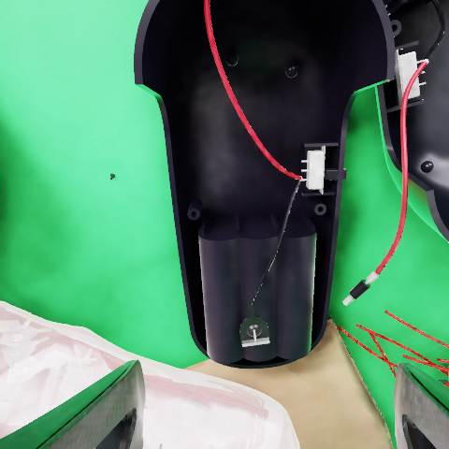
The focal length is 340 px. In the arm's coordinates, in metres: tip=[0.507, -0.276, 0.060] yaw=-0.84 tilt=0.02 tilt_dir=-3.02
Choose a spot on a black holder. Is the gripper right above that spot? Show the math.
Black holder: pixel (252, 147)
Going straight down, the gripper lands at: (264, 310)
Offset right in the image ≈ -0.004 m
Offset up in the image ≈ 0.056 m
Image right, in the arm's axes = (cos(yaw), sin(yaw)) = (cos(-0.84), sin(-0.84)) = (0.667, -0.745)
Image up, in the arm's axes = (-sin(yaw), cos(yaw)) = (0.745, 0.667)
Move = offset right × image right + offset up × image up = -0.004 × (0.667, -0.745) + 0.056 × (0.745, 0.667) = (0.039, 0.040) m
Goal = tip + move = (0.507, -0.276) + (0.039, 0.040) = (0.546, -0.236) m
Length of the move = √(0.039² + 0.040²) = 0.056 m
Lined up (within 0.02 m)? 0.056 ≥ 0.02, so no
